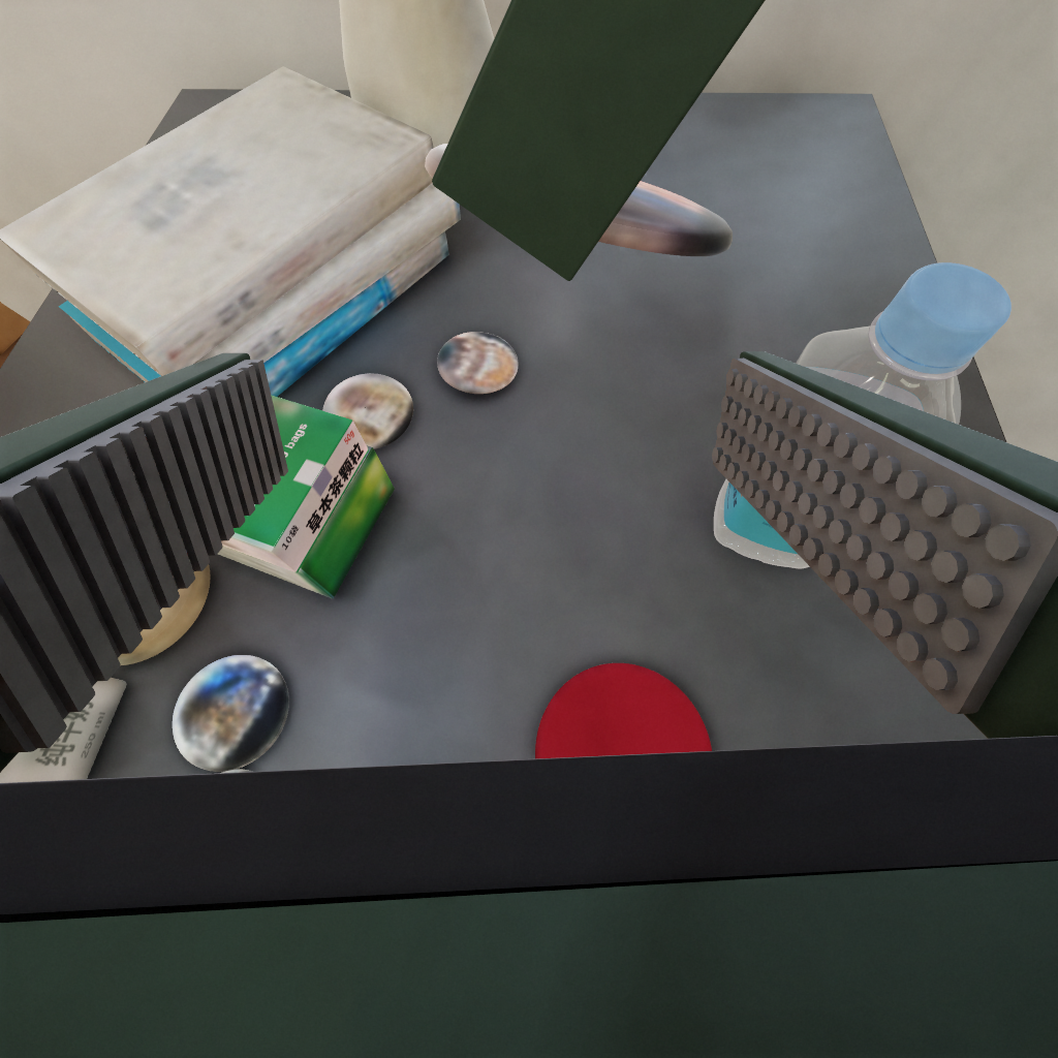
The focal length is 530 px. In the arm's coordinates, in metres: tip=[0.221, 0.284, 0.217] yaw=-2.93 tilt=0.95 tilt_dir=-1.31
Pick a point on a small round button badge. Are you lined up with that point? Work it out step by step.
Small round button badge: pixel (218, 702)
Where the gripper would land if it went straight down: (529, 629)
Gap right in the image ≈ -0.163 m
Gap up in the image ≈ -0.032 m
Image right, in the arm's axes = (cos(yaw), sin(yaw)) = (cos(-2.93), sin(-2.93)) = (-0.978, -0.210)
Image up, in the arm's axes = (-sin(yaw), cos(yaw)) = (0.210, -0.978)
Move = gap right * image right + gap up * image up = -0.163 * (-0.978, -0.210) + (-0.032) * (0.210, -0.978) = (0.153, 0.066) m
Target = tip + move = (0.221, 0.284) + (0.153, 0.066) = (0.374, 0.350) m
Length of the move = sqrt(0.153^2 + 0.066^2) = 0.167 m
Lined up (within 0.02 m)? 0.167 >= 0.02, so no
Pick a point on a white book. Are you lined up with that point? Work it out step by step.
White book: pixel (111, 251)
Where the gripper would land if it went straight down: (529, 629)
Gap right in the image ≈ -0.238 m
Gap up in the image ≈ 0.221 m
Image right, in the arm's axes = (cos(yaw), sin(yaw)) = (cos(-2.93), sin(-2.93)) = (-0.978, -0.210)
Image up, in the arm's axes = (-sin(yaw), cos(yaw)) = (0.210, -0.978)
Move = gap right * image right + gap up * image up = -0.238 * (-0.978, -0.210) + 0.221 * (0.210, -0.978) = (0.279, -0.166) m
Target = tip + move = (0.221, 0.284) + (0.279, -0.166) = (0.500, 0.118) m
Length of the move = sqrt(0.279^2 + (-0.166)^2) = 0.325 m
Lined up (within 0.02 m)? 0.325 >= 0.02, so no
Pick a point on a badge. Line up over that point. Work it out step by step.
Badge: pixel (494, 372)
Where the gripper would land if it went straight down: (529, 629)
Gap right in the image ≈ -0.016 m
Gap up in the image ≈ 0.178 m
Image right, in the arm's axes = (cos(yaw), sin(yaw)) = (cos(-2.93), sin(-2.93)) = (-0.978, -0.210)
Image up, in the arm's axes = (-sin(yaw), cos(yaw)) = (0.210, -0.978)
Move = gap right * image right + gap up * image up = -0.016 * (-0.978, -0.210) + 0.178 * (0.210, -0.978) = (0.053, -0.171) m
Target = tip + move = (0.221, 0.284) + (0.053, -0.171) = (0.274, 0.113) m
Length of the move = sqrt(0.053^2 + (-0.171)^2) = 0.179 m
Lined up before the move (within 0.02 m)? 0.179 >= 0.02, so no
